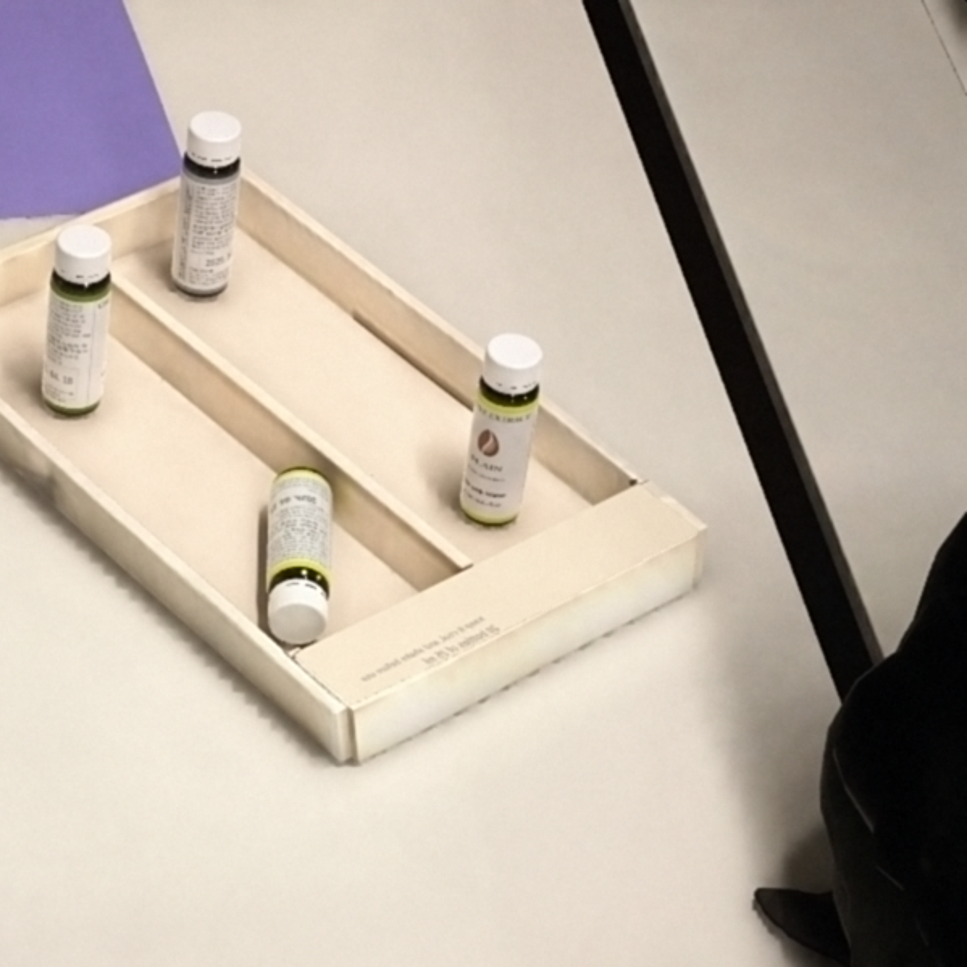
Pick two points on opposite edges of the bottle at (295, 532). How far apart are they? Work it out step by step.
Real span ≈ 2.4 cm
Endpoints: (268, 532), (332, 533)
Apparent span = √((332 - 268)² + (533 - 532)²) = 64 px
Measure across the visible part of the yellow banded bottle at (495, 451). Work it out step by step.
Real span ≈ 2.3 cm
Endpoints: (468, 447), (529, 457)
Apparent span = √((529 - 468)² + (457 - 447)²) = 62 px
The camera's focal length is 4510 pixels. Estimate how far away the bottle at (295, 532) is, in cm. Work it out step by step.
Distance = focal length · real span / apparent span = 4510 · 2.4 / 64 = 169.1 cm
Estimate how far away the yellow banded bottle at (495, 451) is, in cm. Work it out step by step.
Distance = focal length · real span / apparent span = 4510 · 2.3 / 62 = 167.3 cm
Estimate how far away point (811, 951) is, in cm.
155.9
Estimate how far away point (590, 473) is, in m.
1.726
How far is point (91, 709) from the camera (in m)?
1.628
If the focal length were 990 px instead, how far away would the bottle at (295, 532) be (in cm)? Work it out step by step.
Distance = focal length · real span / apparent span = 990 · 2.4 / 64 = 37.1 cm
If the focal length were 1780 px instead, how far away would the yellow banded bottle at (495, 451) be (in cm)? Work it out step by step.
Distance = focal length · real span / apparent span = 1780 · 2.3 / 62 = 66.0 cm
